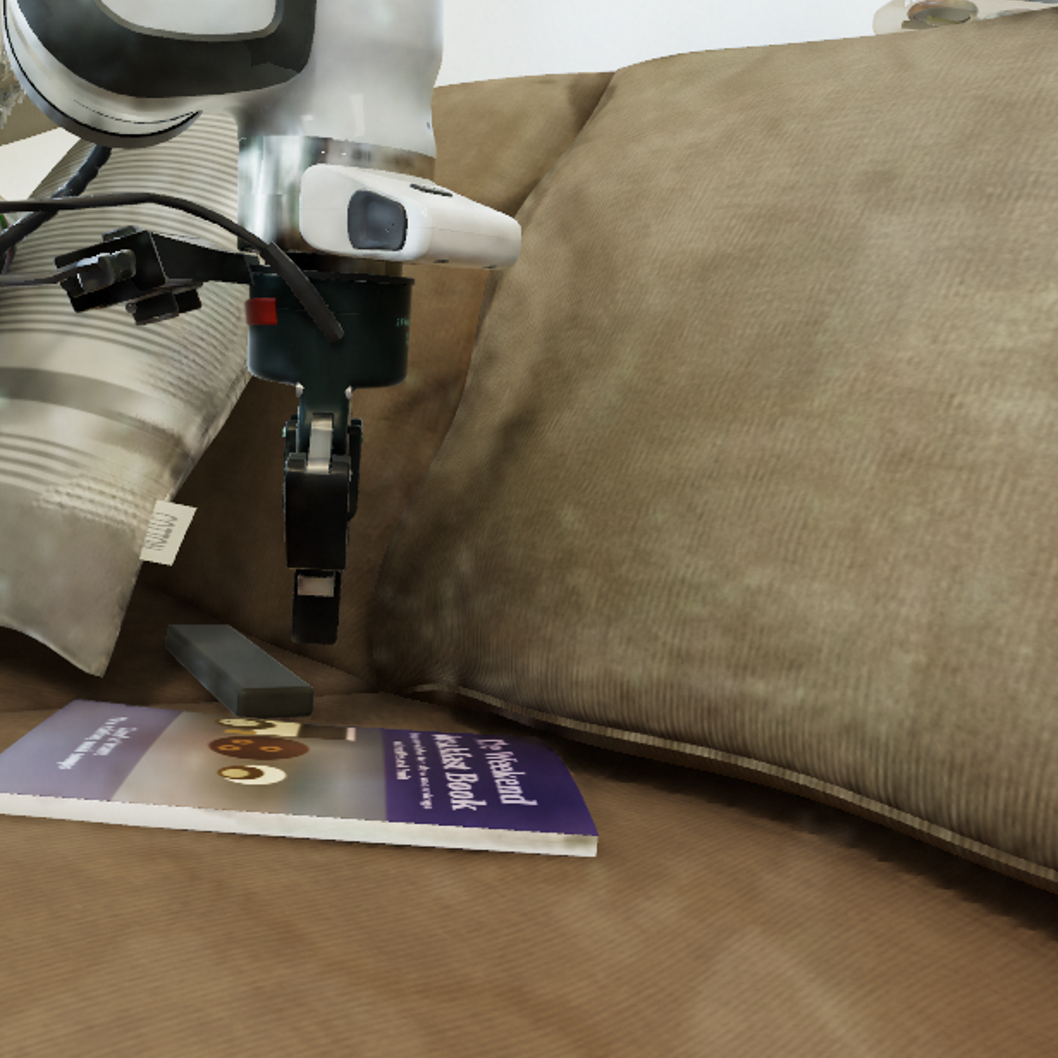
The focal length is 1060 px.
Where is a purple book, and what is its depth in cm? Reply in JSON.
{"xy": [303, 780], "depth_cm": 41.8}
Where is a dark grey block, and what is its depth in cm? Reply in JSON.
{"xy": [203, 652], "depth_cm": 61.3}
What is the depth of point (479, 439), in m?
0.587
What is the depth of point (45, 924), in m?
0.299
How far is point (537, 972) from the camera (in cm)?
32.5
